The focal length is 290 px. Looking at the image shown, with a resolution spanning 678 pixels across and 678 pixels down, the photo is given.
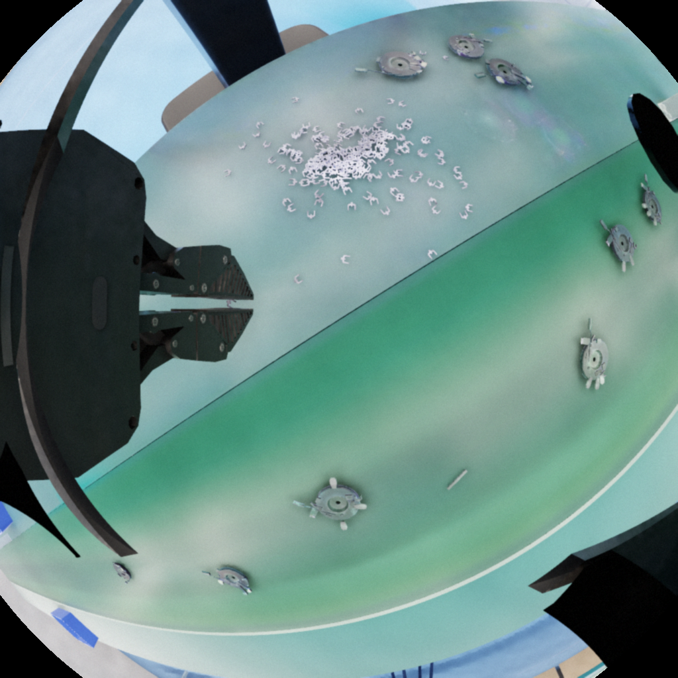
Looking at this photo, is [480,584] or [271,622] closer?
[480,584]

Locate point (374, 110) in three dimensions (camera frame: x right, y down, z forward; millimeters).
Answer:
(32, -208, 209)

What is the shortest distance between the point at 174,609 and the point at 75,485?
653mm

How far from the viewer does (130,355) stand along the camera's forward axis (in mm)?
68

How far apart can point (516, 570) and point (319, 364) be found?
14.99 inches

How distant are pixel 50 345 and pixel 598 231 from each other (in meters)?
0.383

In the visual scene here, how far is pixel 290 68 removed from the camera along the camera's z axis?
207mm

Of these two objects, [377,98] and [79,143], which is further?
[377,98]

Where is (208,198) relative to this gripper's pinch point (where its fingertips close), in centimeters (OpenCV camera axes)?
(-4.4, -10.3, 2.6)

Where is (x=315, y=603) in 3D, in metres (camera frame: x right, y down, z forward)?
(-0.031, 0.353, 0.277)

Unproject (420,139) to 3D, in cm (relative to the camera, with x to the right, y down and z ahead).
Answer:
(7.2, -17.6, 20.9)

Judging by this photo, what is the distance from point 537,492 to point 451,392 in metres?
0.174

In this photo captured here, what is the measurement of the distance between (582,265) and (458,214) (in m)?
0.142

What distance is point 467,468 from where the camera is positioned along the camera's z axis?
9.46 inches

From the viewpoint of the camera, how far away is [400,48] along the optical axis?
19.5 centimetres

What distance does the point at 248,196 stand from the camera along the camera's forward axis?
22.6 cm

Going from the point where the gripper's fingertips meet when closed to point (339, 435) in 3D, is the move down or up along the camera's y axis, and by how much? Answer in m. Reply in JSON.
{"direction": "down", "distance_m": 0.109}

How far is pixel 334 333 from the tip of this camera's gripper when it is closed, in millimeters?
81

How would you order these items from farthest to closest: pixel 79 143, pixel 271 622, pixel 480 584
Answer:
pixel 271 622
pixel 480 584
pixel 79 143

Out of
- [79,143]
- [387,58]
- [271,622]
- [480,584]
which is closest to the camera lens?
[79,143]

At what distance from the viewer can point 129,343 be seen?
2.65 inches

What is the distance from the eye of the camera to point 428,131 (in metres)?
0.207

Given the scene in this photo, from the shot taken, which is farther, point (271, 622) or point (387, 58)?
point (271, 622)

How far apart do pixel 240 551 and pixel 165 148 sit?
0.464 m

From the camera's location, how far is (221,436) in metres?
0.255

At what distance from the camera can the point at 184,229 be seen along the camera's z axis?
233 mm

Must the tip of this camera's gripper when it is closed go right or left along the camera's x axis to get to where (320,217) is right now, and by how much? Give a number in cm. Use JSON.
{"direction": "right", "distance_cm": 5.9}
